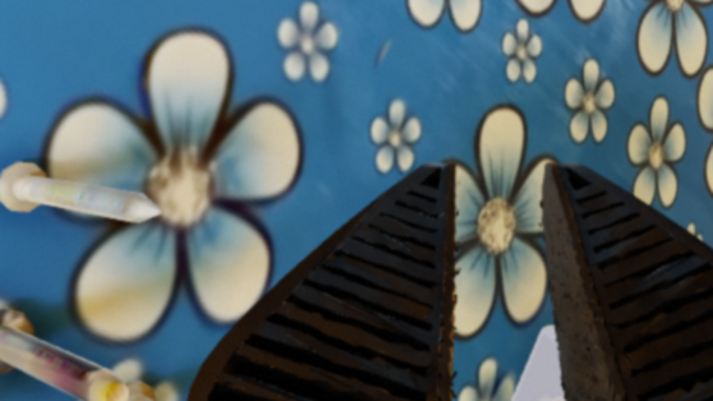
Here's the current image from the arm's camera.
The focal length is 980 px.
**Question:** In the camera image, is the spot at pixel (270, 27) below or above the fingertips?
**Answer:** The spot at pixel (270, 27) appears above the fingertips in the camera image.

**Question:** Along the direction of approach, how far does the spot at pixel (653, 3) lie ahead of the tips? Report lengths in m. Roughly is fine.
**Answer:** 0.17 meters.

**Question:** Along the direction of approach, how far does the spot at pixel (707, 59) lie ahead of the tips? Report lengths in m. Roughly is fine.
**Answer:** 0.18 meters.

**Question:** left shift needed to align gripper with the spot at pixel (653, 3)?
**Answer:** no

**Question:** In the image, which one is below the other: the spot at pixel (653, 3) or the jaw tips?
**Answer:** The jaw tips appear below the spot at pixel (653, 3) in the image.

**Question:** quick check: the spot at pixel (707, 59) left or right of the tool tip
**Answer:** Pretty sure it's right.

